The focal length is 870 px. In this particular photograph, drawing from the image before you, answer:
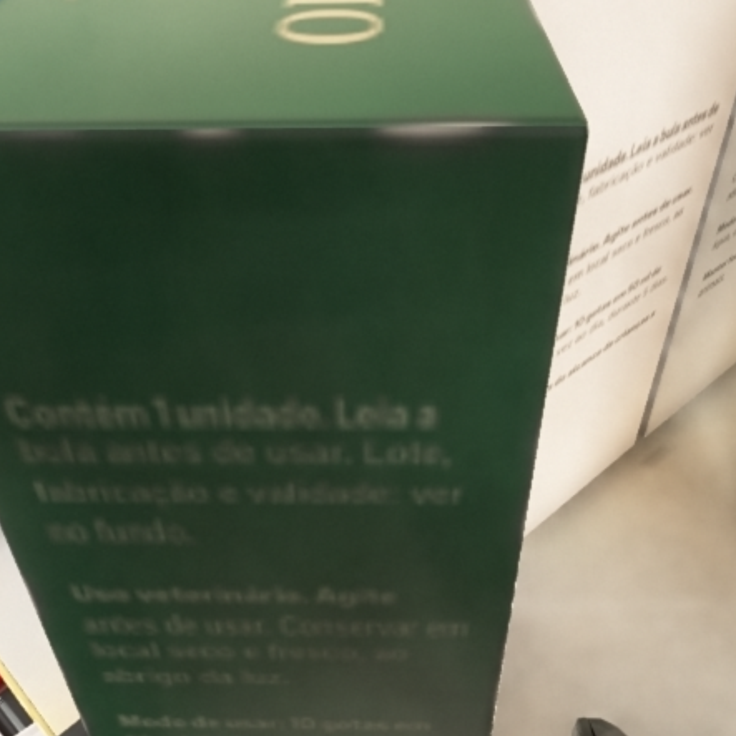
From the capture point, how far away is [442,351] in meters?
0.042

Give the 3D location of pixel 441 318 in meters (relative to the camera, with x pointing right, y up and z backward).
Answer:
(0.003, 0.002, -0.041)

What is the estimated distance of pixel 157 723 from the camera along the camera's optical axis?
64 millimetres

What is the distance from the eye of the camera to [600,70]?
9.9 centimetres

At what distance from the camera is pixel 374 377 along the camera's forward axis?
0.043 metres

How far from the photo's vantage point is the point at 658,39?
10.4 centimetres

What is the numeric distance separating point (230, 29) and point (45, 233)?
15 millimetres

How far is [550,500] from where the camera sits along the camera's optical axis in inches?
5.93

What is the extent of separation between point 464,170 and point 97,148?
15 millimetres

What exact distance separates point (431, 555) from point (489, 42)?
0.028 metres

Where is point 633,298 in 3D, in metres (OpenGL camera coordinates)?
(0.041, 0.011, -0.135)

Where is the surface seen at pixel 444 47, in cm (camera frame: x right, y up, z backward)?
(0.4, 1.5, -4.3)

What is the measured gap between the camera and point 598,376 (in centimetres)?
14.0

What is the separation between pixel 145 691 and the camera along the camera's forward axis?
6.1 centimetres

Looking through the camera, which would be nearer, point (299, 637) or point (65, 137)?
point (65, 137)

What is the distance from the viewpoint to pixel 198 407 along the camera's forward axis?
0.044m

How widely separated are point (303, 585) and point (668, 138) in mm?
90

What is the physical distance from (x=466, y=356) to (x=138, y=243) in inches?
0.63
